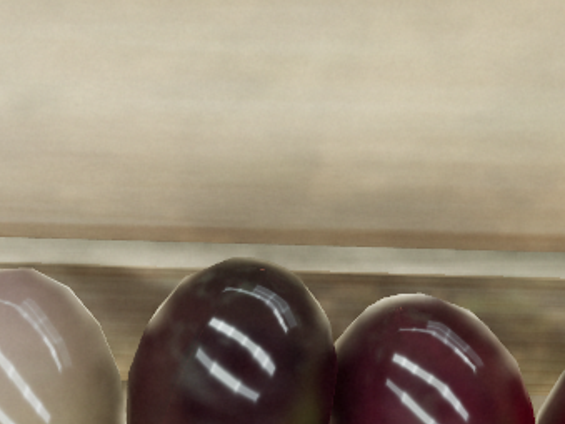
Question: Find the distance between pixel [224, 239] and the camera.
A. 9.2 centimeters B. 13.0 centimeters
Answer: A

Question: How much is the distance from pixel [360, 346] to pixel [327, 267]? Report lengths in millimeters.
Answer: 20 millimeters

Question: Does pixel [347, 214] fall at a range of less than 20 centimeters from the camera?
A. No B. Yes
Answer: B

